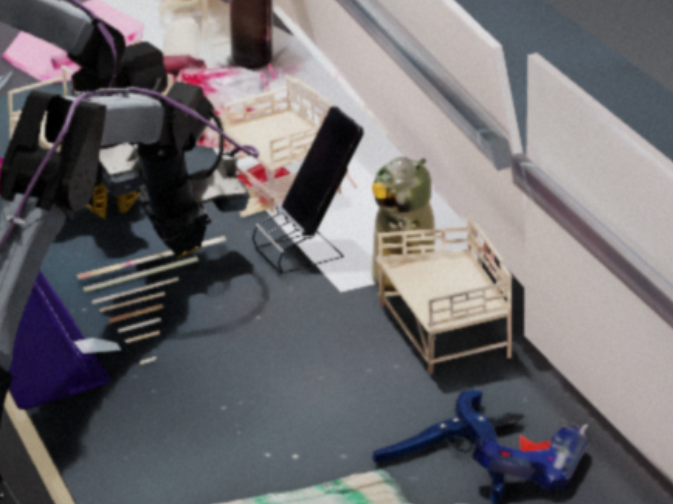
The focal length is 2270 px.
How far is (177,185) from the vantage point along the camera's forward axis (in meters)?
2.887

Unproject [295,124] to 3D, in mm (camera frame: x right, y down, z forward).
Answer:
(-57, -177, 3171)

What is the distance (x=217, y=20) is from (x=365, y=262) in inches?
30.02

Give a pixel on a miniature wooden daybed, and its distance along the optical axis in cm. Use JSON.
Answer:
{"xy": [458, 298], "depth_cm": 280.3}

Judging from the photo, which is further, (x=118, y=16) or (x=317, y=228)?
(x=118, y=16)

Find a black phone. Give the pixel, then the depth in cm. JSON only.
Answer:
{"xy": [324, 154], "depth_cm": 296.6}

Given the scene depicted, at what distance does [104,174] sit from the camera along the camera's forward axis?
9.819ft

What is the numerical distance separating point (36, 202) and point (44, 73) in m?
0.921

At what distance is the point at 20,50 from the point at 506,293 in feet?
3.551

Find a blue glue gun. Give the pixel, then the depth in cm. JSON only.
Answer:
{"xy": [535, 459], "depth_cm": 257.6}

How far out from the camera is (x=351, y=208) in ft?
10.232

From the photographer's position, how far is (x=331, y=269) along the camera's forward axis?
298.6cm

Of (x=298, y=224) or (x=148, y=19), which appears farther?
(x=148, y=19)

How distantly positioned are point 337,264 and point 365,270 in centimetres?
4.0

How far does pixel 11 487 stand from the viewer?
12.444 feet

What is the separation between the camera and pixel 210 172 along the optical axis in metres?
2.887

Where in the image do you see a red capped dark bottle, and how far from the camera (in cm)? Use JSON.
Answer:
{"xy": [253, 5], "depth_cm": 341.9}

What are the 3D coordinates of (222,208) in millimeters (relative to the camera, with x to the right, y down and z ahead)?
(-148, -56, 2945)

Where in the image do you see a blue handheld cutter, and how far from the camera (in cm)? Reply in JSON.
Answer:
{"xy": [434, 433], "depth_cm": 264.9}

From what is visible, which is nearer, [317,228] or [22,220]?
[22,220]

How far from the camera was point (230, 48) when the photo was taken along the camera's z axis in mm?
3534

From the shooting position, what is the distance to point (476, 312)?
9.056ft
